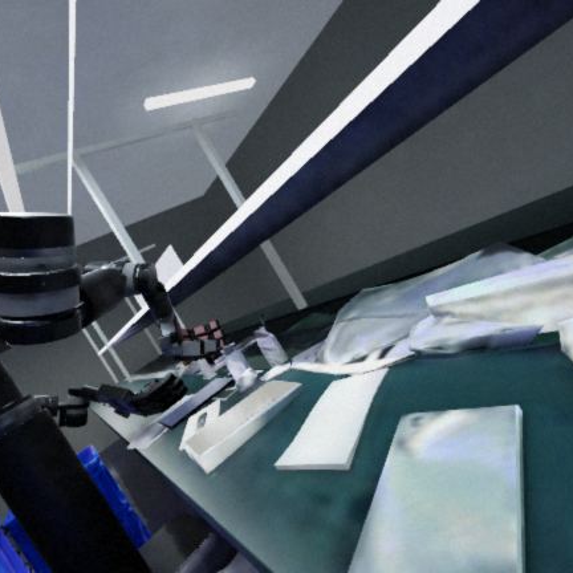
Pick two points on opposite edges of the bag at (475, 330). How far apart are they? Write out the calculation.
True size ≈ 20.1 cm
Opposite edges: (408, 336), (543, 326)
Size in the image = √((543 − 408)² + (336 − 326)²) = 135 px
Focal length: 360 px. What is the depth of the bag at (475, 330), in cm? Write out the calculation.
Distance = focal length × true size ÷ size in the image = 360 × 20.1 ÷ 135 = 53.6 cm
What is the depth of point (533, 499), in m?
0.274
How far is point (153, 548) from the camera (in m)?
1.145
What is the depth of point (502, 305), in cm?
50.1
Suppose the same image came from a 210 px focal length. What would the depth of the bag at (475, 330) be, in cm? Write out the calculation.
Distance = focal length × true size ÷ size in the image = 210 × 20.1 ÷ 135 = 31.3 cm
